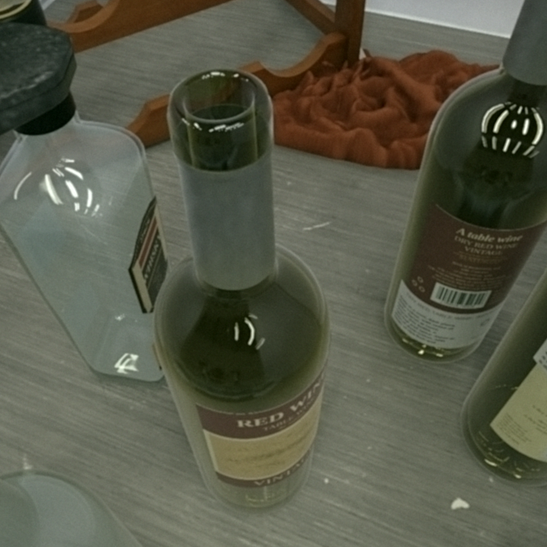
Q1. Could you estimate how far the brown wooden wine rack at <160, 6> is from the camera? (Unit: centimetres) Tell me briefly.
A1. It's about 47.6 cm away.

Q2. Using depth, how far is the brown wooden wine rack at <160, 6> from the green wine bottle at <270, 318>? (Unit: centimetres) Tell me briefly.
A2. roughly 36.0 cm

Q3. Q: distance between the spot at pixel <355, 537> and the spot at pixel <396, 155>? (Unit: centimetres) Tell me briefly.
A3. roughly 32.4 cm

Q4. The green wine bottle at <270, 318> is less than 14 cm from camera, true?
A4. no

